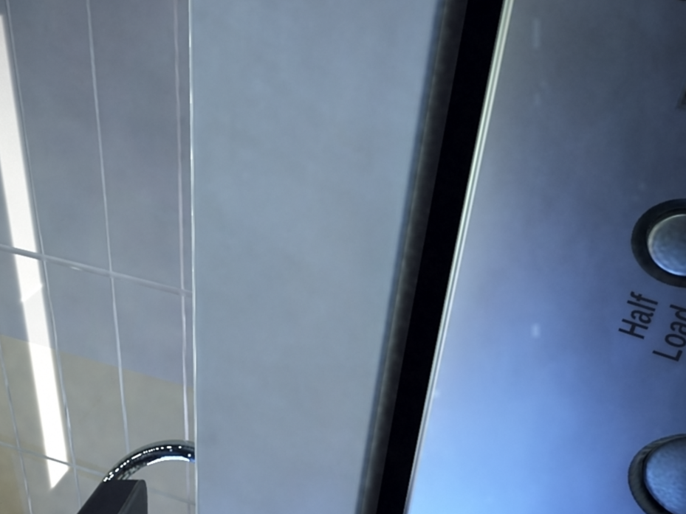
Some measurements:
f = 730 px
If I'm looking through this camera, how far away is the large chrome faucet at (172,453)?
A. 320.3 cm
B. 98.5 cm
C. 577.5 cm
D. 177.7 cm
B

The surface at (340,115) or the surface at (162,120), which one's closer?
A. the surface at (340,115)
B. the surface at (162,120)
A

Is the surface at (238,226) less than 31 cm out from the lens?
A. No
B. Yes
B

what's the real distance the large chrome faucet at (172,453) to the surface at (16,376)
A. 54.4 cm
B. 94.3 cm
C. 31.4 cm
C

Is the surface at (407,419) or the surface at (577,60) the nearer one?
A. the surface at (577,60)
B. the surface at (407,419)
A

